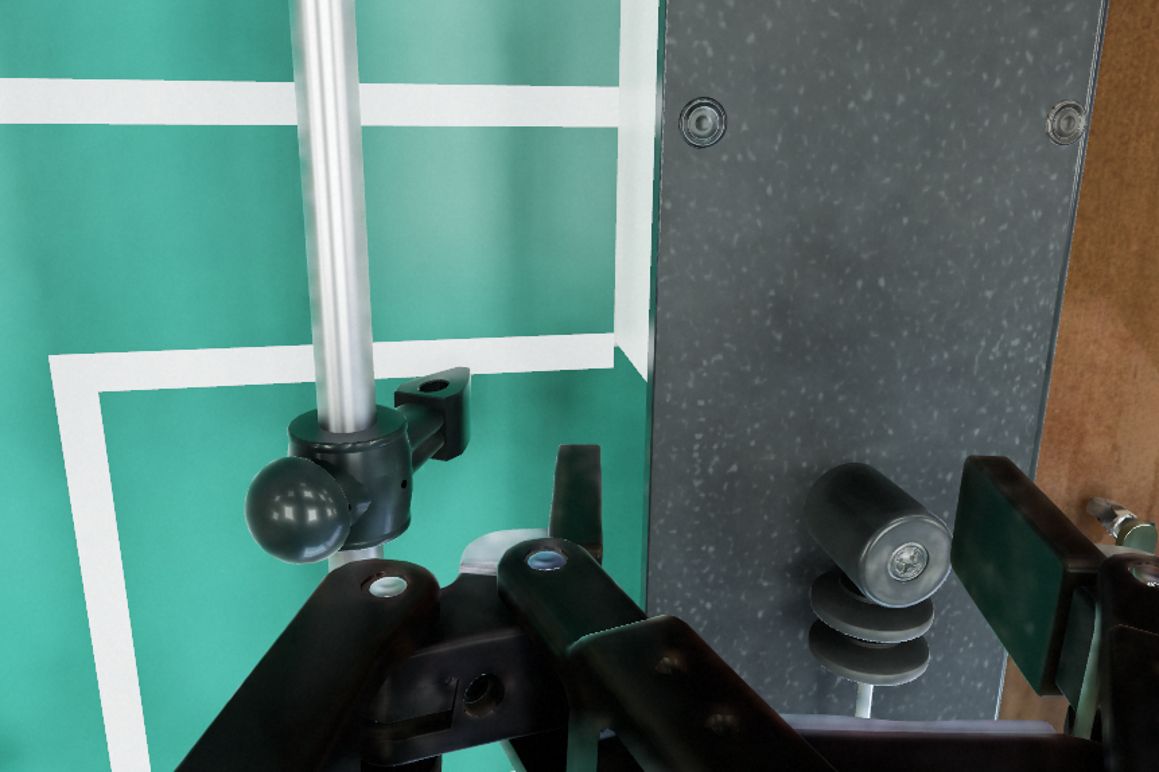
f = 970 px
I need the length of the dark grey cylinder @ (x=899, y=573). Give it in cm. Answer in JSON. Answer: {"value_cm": 4.1}
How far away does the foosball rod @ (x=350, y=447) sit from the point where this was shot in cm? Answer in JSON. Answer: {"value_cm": 25.8}
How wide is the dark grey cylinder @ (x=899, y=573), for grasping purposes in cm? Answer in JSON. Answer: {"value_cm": 2.5}
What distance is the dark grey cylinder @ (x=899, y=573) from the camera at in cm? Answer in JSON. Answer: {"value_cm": 23.8}
